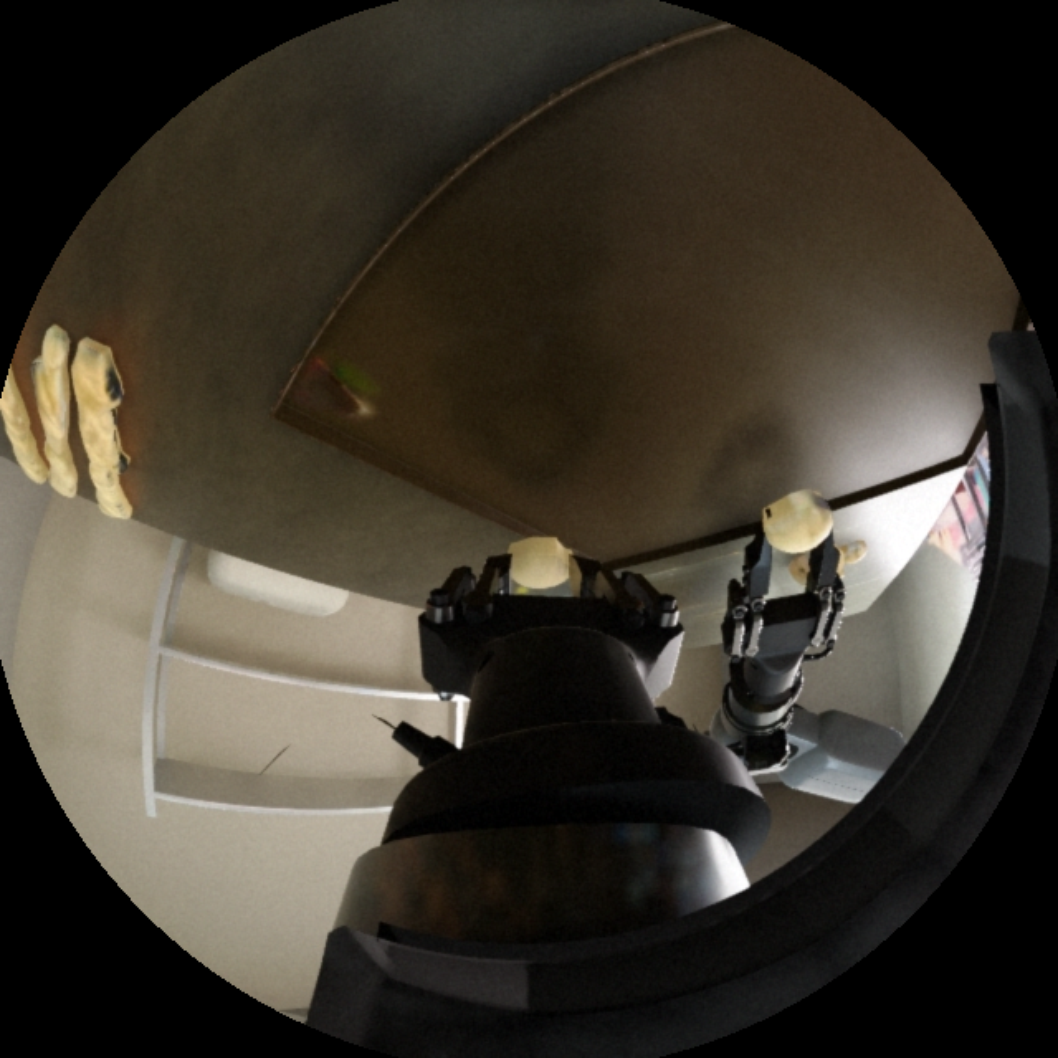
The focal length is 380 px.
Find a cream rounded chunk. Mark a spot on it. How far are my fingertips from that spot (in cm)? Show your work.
Where the fingertips would meet: at (540, 557), depth ~ 23.8 cm
Cream rounded chunk: at (536, 571), depth ~ 21.1 cm
Forward = object depth - fingertip depth = 21.1 - 23.8 = -2.7 cm
Right of the fingertips ~ -0.3 cm
Down from the fingertips ~ 0.5 cm
Straight-line distance = sqrt(forward**2 + right**2 + down**2) = sqrt((-2.7)**2 + (-0.3)**2 + 0.5**2) = 2.8 cm
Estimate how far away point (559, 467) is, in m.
0.263
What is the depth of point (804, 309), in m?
0.124
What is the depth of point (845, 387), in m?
0.162
